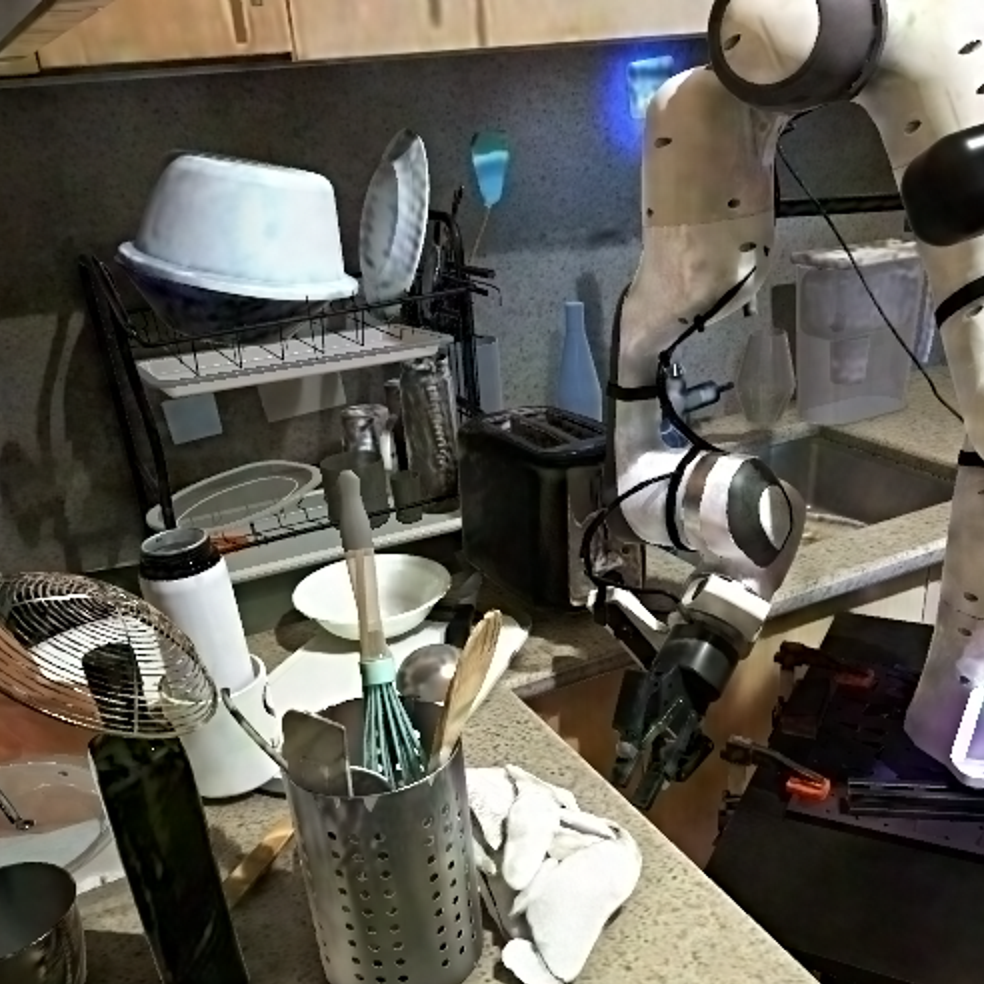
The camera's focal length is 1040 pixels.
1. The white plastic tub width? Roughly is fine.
Roughly 0.22 meters.
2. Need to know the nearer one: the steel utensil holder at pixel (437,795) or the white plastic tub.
The steel utensil holder, I think.
